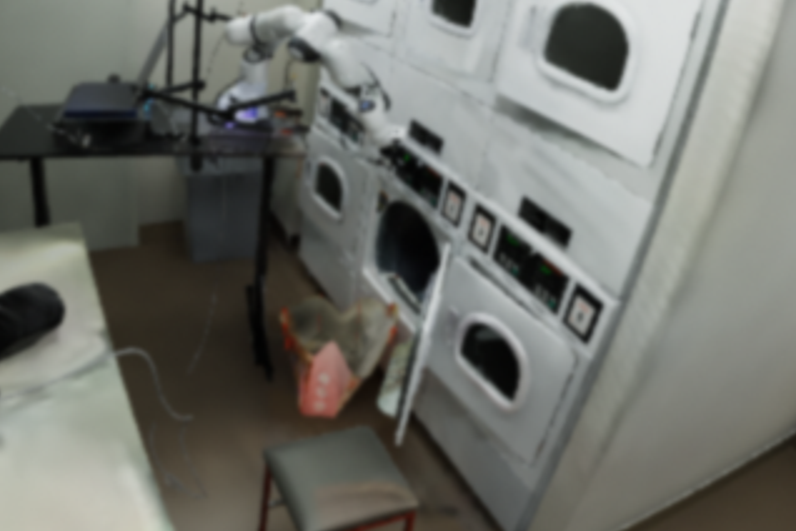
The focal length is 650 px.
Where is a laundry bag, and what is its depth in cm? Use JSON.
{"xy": [319, 394], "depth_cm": 269.2}
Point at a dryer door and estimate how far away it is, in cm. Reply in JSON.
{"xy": [496, 364], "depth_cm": 209.6}
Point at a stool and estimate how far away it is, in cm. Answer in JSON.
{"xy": [369, 487], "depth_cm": 176.1}
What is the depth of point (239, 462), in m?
2.424
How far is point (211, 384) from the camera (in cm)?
275.7
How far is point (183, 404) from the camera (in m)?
2.625
